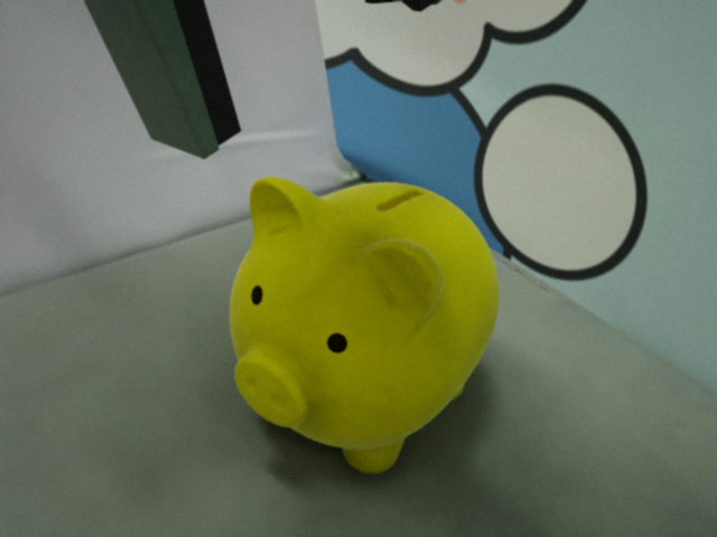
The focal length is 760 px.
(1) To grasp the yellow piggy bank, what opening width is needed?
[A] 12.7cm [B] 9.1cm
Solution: B
